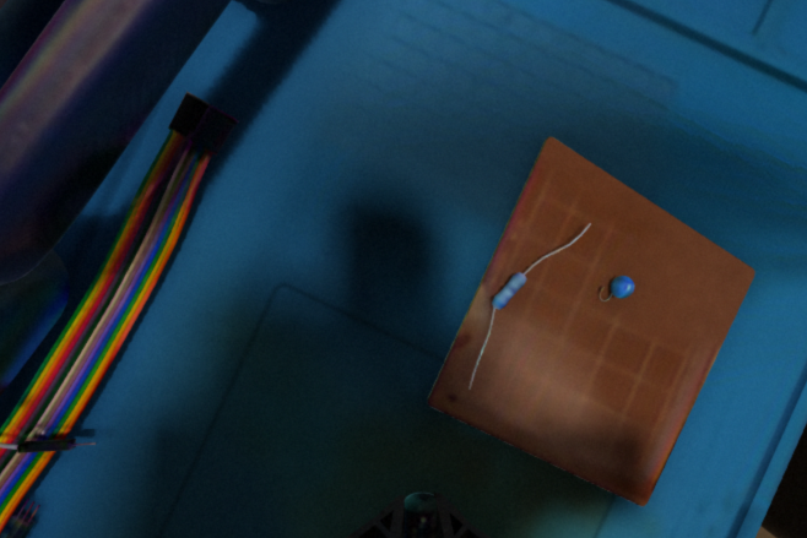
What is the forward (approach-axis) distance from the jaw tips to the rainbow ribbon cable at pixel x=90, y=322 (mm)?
Roughly 18 mm ahead of the tips.

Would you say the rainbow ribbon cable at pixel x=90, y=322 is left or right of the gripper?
Left, as far as I can tell.

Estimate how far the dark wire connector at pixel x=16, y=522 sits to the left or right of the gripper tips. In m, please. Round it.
It's 0.12 m to the left.

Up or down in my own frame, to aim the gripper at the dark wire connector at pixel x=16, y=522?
You'd move down.

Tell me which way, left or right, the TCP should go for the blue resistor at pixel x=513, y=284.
I'm going with right.

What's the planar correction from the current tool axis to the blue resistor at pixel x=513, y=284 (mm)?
The gripper should go 27 mm to the right and 60 mm up.

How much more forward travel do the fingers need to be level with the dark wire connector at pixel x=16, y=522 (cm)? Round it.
Something like 2 cm.

